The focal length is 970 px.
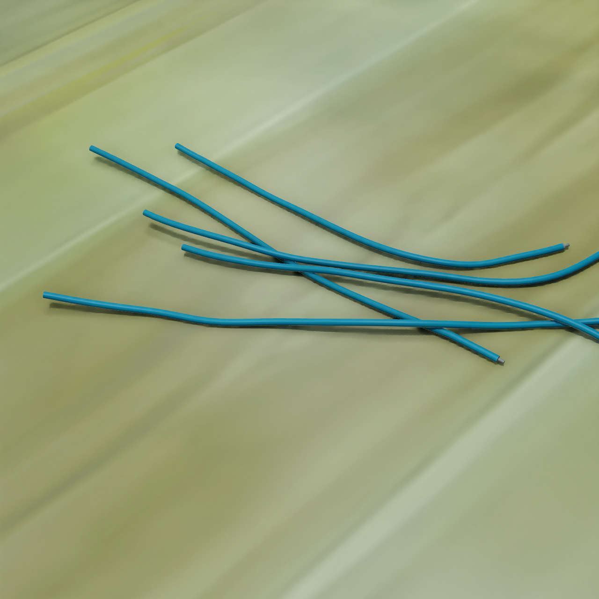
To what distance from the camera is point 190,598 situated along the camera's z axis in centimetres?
23.0

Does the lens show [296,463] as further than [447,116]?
No

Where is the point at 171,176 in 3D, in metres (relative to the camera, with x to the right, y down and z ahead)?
(-0.045, -0.043, 0.339)

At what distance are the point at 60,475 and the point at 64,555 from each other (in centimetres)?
2.4

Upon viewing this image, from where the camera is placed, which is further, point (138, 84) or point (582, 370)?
point (138, 84)

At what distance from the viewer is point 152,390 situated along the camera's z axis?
0.898ft

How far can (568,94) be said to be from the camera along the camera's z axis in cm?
36.1

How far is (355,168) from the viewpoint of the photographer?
33.7 centimetres

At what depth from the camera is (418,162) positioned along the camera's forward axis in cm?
33.8

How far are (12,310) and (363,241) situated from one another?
112 millimetres

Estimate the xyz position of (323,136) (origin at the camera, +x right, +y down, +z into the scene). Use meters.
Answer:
(0.009, -0.059, 0.350)

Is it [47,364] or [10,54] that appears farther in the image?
[10,54]

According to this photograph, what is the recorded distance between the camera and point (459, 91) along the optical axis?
36.5 centimetres

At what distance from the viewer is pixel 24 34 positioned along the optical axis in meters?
0.408

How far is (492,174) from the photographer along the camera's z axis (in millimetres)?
331

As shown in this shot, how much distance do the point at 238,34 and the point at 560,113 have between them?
136 mm

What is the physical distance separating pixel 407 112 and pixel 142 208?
105mm

